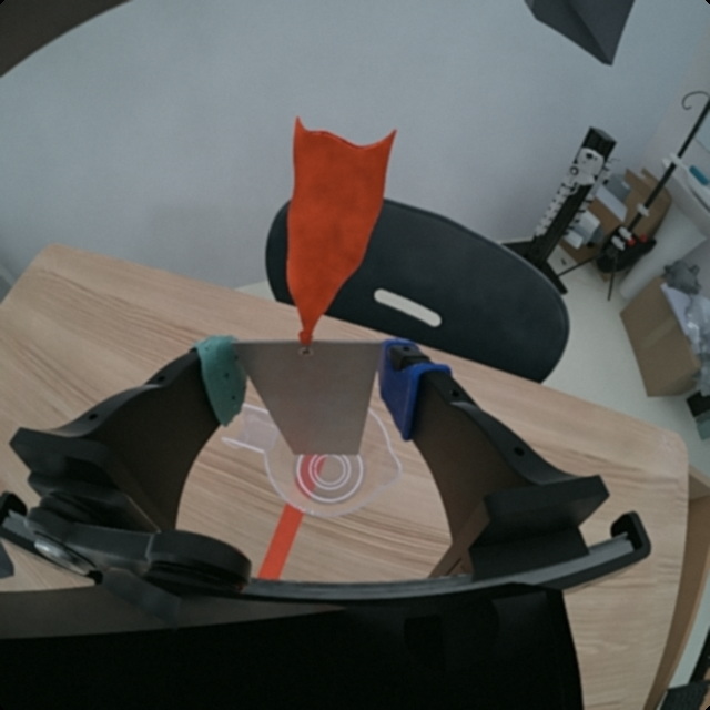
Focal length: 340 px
- How far away from the viewer does the spot at column 514, row 255 sit? Give it in cm. Use a full sentence.
- The range from the camera to the spot at column 514, row 255 is 39.0cm.
- How far away from the viewer does the grey metal plate at column 343, row 374 sit? Give it in cm. Use a full sentence.
- The range from the camera to the grey metal plate at column 343, row 374 is 11.2cm.
- How far away from the viewer does the orange tape at column 284, row 537 sit? Give it in cm. Use a full sentence.
- The range from the camera to the orange tape at column 284, row 537 is 28.4cm.
- How far away from the viewer does the spot at column 513, row 523 sit? Give it in cm. Use a full sentence.
- The range from the camera to the spot at column 513, row 523 is 5.1cm.
